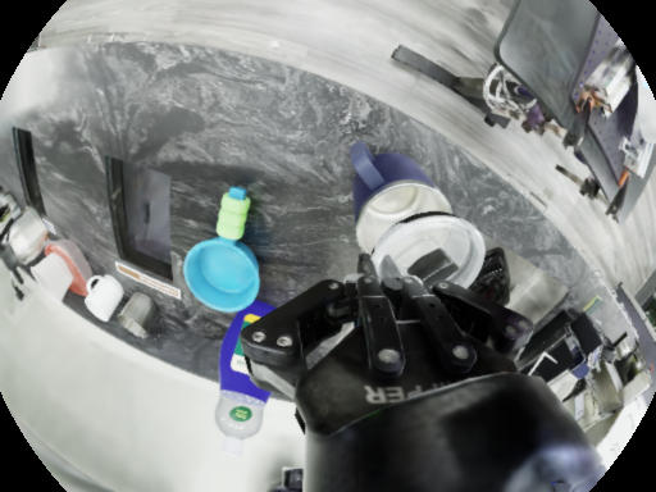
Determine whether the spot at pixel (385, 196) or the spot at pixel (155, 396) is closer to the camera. That's the spot at pixel (385, 196).
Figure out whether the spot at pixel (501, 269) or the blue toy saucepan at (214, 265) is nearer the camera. Should be the blue toy saucepan at (214, 265).
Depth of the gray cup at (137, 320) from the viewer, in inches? Somewhere near 16.1 inches.
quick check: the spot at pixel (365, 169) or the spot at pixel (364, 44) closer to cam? The spot at pixel (365, 169).
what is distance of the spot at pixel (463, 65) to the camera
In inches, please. I'd say 31.2 inches.
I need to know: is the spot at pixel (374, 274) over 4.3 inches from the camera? yes
